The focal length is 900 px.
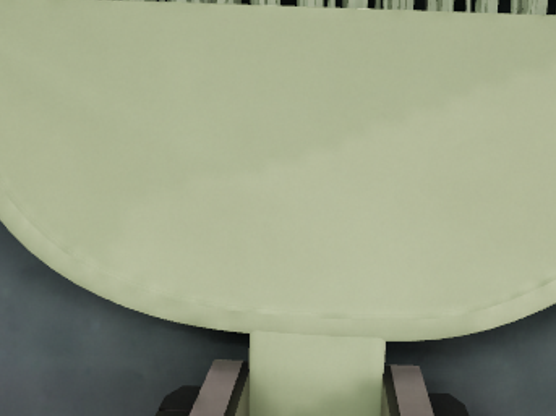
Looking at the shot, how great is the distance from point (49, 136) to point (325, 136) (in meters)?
0.042

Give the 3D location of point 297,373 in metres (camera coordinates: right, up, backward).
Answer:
(0.003, -0.028, -0.149)

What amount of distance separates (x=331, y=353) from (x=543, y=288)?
3.6 cm

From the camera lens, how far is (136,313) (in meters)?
0.168

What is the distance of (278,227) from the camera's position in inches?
5.64

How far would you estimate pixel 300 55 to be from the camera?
13.6 cm

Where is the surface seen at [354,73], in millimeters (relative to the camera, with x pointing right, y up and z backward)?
(12, 20, -136)

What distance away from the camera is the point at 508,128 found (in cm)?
13.6

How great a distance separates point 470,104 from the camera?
136 mm

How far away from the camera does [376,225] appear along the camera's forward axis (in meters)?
0.142

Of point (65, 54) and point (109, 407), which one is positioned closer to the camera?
point (65, 54)

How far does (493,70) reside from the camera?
0.440 ft

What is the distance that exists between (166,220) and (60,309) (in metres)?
0.037

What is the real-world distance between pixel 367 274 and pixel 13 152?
58mm

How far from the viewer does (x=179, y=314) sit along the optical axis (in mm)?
148

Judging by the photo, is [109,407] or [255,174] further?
[109,407]
